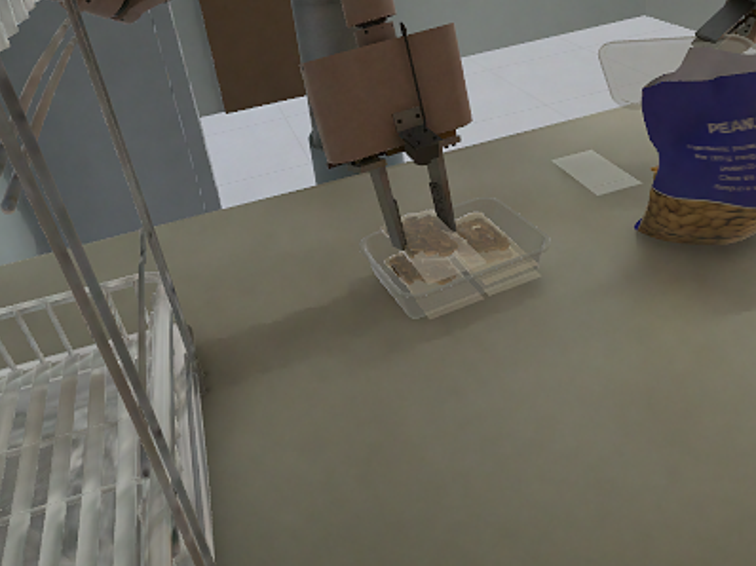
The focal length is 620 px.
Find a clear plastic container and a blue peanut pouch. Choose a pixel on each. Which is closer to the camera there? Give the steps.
Clear plastic container: at (521, 230), depth ≈ 63.9 cm
Blue peanut pouch: at (726, 105), depth ≈ 55.0 cm
Comparison: 55.0 < 63.9
Answer: blue peanut pouch
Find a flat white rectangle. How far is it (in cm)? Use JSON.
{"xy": [603, 183], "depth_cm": 74.1}
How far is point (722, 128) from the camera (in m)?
0.555
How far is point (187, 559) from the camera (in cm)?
39.8
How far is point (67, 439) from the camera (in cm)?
46.3
